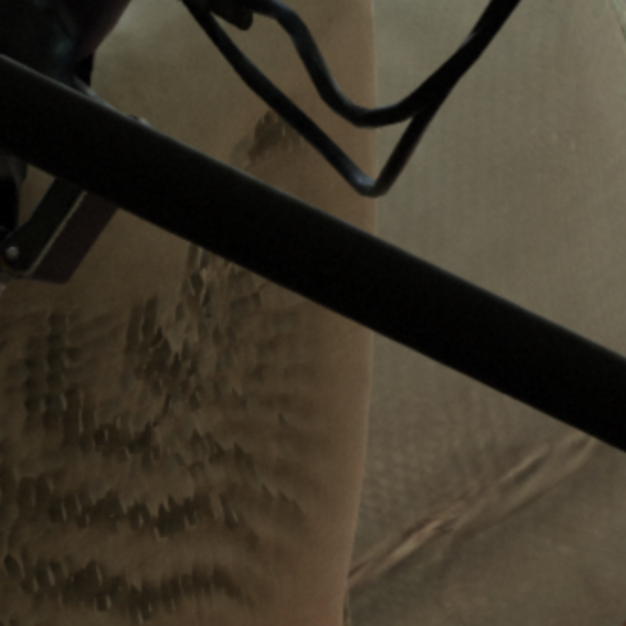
Which sits closer to the camera, the spot at pixel (530, 381) or the spot at pixel (272, 576), in this frame? -> spot at pixel (530, 381)
What depth does the camera see the spot at pixel (138, 560) at? In feet, please. Round it. Number only. -> 6
So is the spot at pixel (202, 466) further from the camera than 10ft, would you say? Answer yes or no. -> no
At what distance from the camera does the spot at pixel (21, 372) appear? In feet, please. Round it. Number only. -> 6
I need to know if the spot at pixel (332, 25) is closer than 8ft to the camera. Answer yes or no. -> yes
What distance is the spot at pixel (151, 114) from the camera at? In feet, please. Round it. Number only. -> 6
